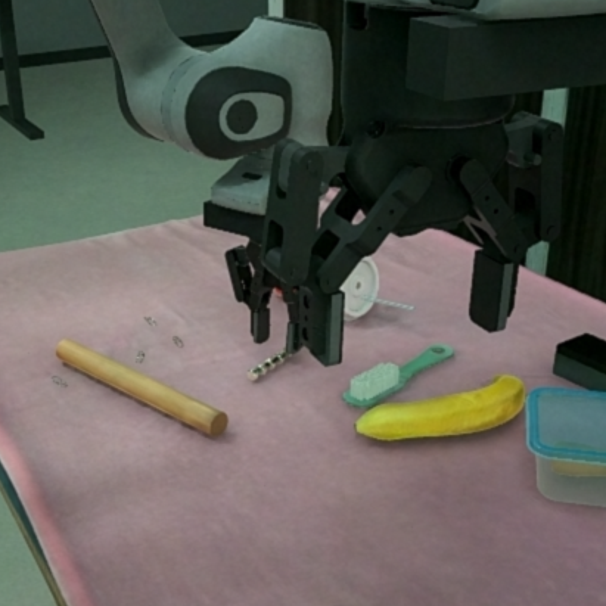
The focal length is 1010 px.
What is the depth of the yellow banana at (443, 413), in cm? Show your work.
Actual size ≈ 16.7 cm
Edges: (364, 434), (524, 393)
Size in pixels = √((524 − 364)² + (434 − 393)²) = 165 px
Depth = focal length × actual size / size in pixels = 1010 × 16.7 / 165 = 102.2 cm
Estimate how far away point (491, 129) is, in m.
0.450
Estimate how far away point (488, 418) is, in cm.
96.5
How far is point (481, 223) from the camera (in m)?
0.472
